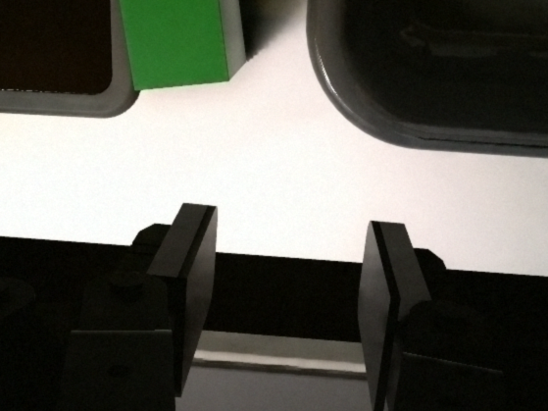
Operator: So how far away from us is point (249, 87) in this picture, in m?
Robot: Approx. 0.245 m.
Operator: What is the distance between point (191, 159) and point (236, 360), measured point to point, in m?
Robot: Approx. 0.189 m.
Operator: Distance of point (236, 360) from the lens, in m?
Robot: Approx. 0.416 m.
